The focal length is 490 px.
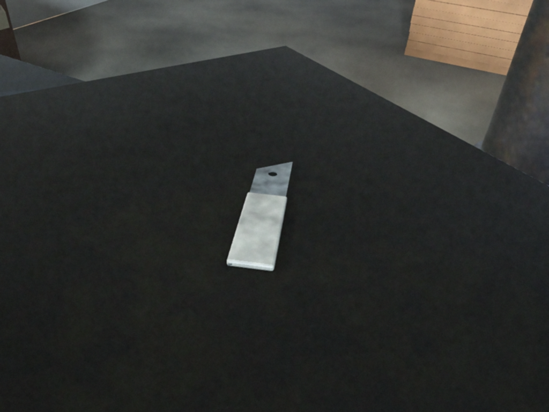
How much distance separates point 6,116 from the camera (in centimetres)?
29.4

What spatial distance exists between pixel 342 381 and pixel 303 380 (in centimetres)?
1.3

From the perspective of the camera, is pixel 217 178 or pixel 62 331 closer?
pixel 62 331

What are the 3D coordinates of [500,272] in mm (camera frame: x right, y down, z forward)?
(95, 28, 205)

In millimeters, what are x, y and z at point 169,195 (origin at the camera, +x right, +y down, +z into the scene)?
(-51, -5, 238)

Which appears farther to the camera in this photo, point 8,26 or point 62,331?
point 8,26

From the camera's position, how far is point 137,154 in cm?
26.6

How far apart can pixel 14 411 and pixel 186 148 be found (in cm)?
16.1

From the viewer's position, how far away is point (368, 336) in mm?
174

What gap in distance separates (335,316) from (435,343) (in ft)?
0.12

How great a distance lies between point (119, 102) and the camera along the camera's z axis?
31.6 cm

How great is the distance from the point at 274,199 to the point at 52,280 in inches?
4.00

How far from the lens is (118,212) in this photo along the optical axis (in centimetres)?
22.5

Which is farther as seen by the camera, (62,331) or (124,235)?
(124,235)

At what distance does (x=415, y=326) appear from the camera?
17.9cm

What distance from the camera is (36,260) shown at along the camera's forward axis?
0.20m

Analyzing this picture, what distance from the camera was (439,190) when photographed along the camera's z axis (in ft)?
0.83

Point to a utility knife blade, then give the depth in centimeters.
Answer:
[263, 211], 22.5 centimeters
